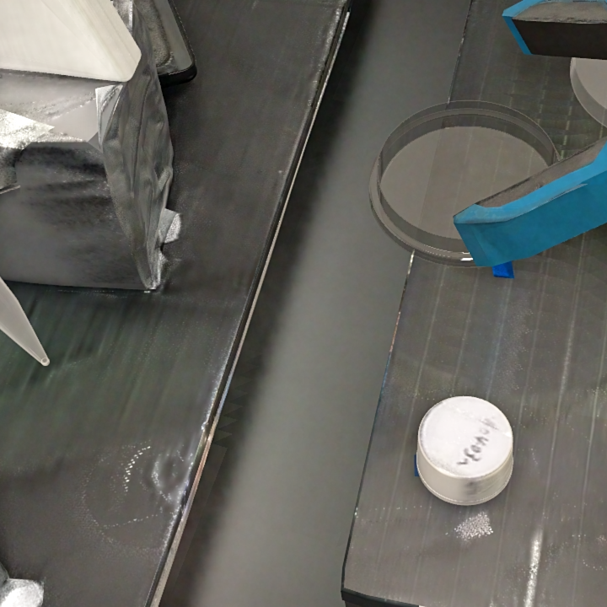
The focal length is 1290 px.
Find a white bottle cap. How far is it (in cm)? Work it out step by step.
Location: (467, 451)
Edges: (464, 396), (464, 504)
Span in the image = 504 − 396 = 108 px
Actual span ≈ 4.5 cm
Depth = focal length × actual span ÷ span in the image = 1290 × 4.5 ÷ 108 = 53.8 cm
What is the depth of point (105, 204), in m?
0.557
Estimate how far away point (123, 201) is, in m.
0.560
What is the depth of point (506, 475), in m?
0.537
